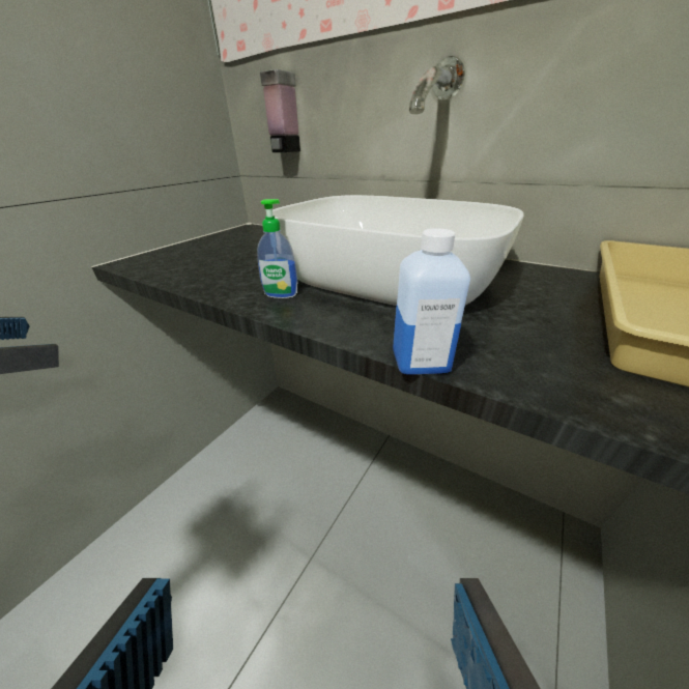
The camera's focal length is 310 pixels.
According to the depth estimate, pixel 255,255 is 0.82 metres from the camera.
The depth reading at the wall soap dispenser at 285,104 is 0.81 metres.
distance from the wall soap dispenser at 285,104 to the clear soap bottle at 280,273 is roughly 0.55 metres
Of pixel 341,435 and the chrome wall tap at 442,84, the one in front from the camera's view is the chrome wall tap at 442,84.
